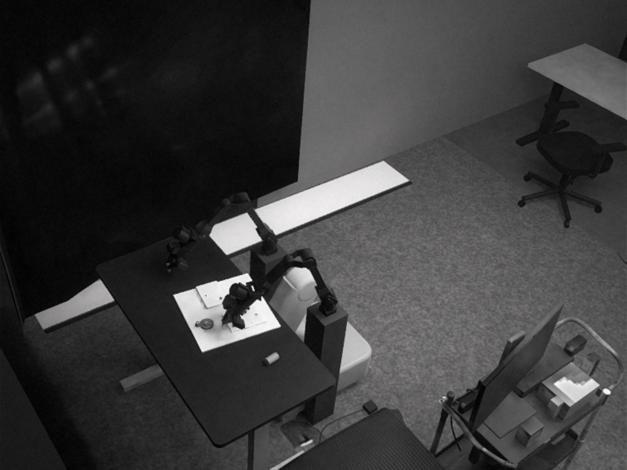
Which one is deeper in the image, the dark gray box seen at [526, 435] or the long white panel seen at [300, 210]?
long white panel

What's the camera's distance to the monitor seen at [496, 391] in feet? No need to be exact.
9

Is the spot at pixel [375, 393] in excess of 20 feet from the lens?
No

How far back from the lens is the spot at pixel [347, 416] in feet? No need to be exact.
13

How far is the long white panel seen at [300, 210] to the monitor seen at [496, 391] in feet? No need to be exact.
9

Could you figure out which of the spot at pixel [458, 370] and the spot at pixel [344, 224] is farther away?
spot at pixel [344, 224]

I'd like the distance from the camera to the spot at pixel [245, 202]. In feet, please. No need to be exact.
11

